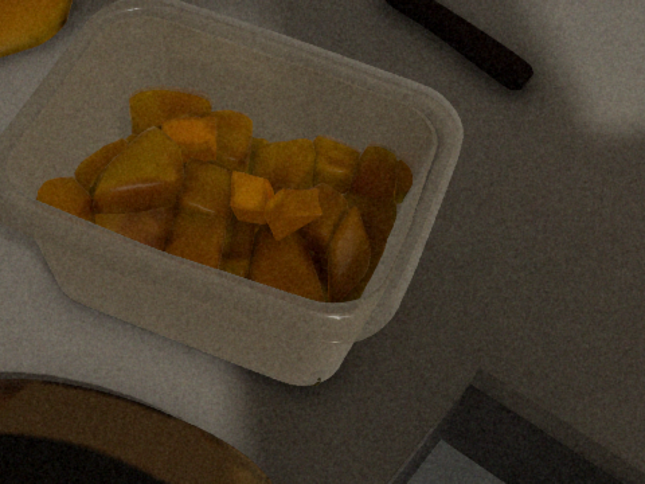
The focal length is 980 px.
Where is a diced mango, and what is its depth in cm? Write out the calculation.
Pixel: (384, 163)
Edges: (352, 176), (394, 183)
Size in the image = √((394 - 352)² + (183 - 176)²) = 43 px
Real size ≈ 1.9 cm
Depth = focal length × real size / size in the image = 980 × 1.9 / 43 = 43.3 cm
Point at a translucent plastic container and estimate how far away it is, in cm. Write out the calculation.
Pixel: (364, 106)
Edges: (22, 105), (419, 258)
Size in the image = √((419 - 22)² + (258 - 105)²) = 425 px
Real size ≈ 16.9 cm
Depth = focal length × real size / size in the image = 980 × 16.9 / 425 = 39.0 cm
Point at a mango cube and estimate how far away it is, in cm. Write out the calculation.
Pixel: (296, 202)
Edges: (267, 222), (318, 193)
Size in the image = √((318 - 267)² + (222 - 193)²) = 59 px
Real size ≈ 2.4 cm
Depth = focal length × real size / size in the image = 980 × 2.4 / 59 = 39.9 cm
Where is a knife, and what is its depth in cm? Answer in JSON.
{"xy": [493, 61], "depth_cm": 54.3}
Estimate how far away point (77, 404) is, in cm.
37.2
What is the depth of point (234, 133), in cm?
44.5
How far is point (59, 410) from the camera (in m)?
0.37
